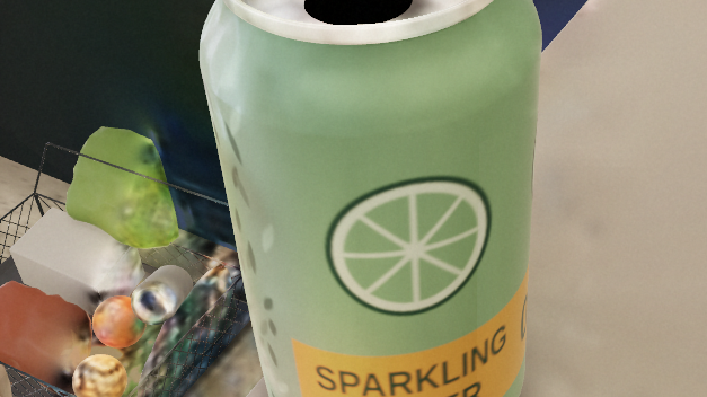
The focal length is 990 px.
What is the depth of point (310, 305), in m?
0.197
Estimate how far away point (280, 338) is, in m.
0.212
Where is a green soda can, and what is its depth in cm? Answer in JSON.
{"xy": [423, 221], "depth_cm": 18.1}
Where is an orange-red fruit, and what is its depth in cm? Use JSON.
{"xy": [113, 324], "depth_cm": 140.1}
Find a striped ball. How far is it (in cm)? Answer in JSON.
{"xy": [93, 384], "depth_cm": 132.3}
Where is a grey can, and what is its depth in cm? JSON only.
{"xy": [176, 284], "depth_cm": 142.9}
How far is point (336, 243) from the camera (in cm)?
18.3
